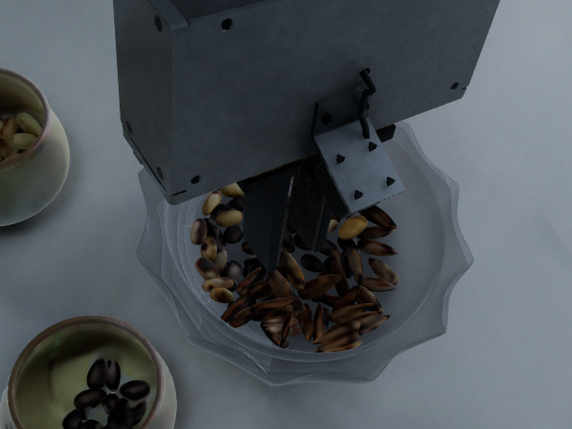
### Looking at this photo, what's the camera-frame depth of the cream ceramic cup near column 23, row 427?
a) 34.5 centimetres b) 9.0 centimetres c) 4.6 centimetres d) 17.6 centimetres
a) 34.5 centimetres

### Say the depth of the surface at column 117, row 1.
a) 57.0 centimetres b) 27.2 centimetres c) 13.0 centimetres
b) 27.2 centimetres

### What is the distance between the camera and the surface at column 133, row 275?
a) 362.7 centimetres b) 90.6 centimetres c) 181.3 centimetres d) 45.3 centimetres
d) 45.3 centimetres

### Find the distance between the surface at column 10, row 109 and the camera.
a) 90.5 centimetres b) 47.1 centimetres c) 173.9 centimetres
b) 47.1 centimetres

